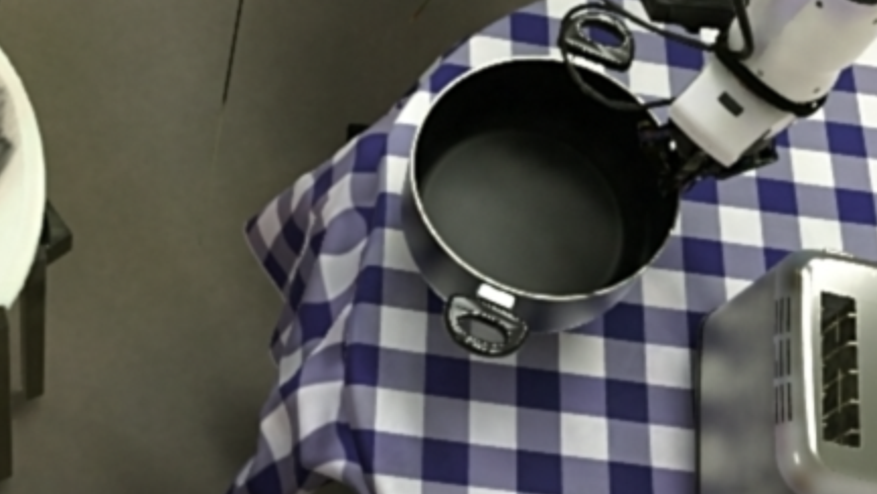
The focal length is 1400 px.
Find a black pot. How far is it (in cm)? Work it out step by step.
Position in the image: (568, 173)
Edges: (481, 67), (592, 319)
Apparent size = √((592 − 481)² + (319 − 67)²) = 275 px
Physical size ≈ 25.2 cm
Distance from the camera = focal length × physical size ÷ apparent size = 1400 × 25.2 ÷ 275 = 128.3 cm
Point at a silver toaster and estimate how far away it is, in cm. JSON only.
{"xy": [851, 373], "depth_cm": 116.5}
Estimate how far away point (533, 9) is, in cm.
151.1
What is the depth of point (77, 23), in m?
2.353
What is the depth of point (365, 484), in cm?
125.2
